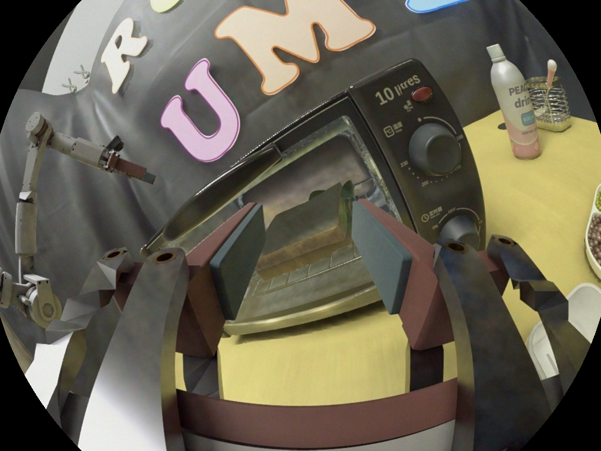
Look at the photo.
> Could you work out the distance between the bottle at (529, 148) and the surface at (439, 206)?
0.301 m.
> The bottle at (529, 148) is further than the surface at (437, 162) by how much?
0.084 m.
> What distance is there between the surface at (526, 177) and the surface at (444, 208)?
0.247 m.
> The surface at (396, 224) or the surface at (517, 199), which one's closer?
The surface at (396, 224).
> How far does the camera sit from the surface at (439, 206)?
0.140 m.
